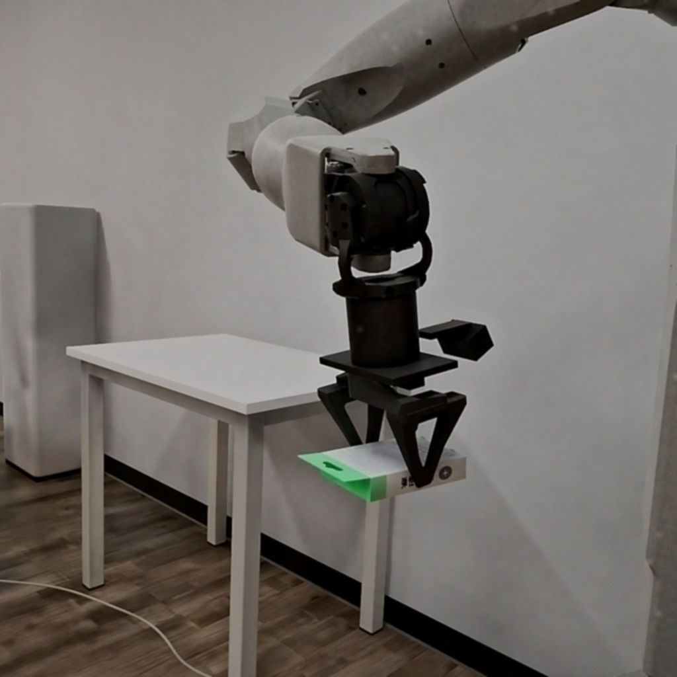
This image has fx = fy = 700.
Distance from camera to the point at x=9, y=652: does it exceed 0.81 metres?
A. No B. Yes
Answer:
B.
Guess how far the point at x=448, y=233 is from the lens.
A. 1.83 metres B. 5.74 metres C. 3.24 metres D. 1.03 metres
Answer:
A.
The point at x=304, y=606 and the point at x=370, y=114: which is further from the camera?
A. the point at x=370, y=114 B. the point at x=304, y=606
Answer:
B.
The point at x=400, y=619 or the point at x=248, y=656: which one is nearer the camera?
A. the point at x=400, y=619 B. the point at x=248, y=656
Answer:
B.
The point at x=95, y=643 — depth?
A. 3.70 metres B. 13.92 metres C. 7.18 metres D. 1.91 metres
Answer:
D.
Find the real distance, not the image one, between the point at x=370, y=114 and the point at x=400, y=619.
A. 1.60 metres B. 0.74 metres
Answer:
A.
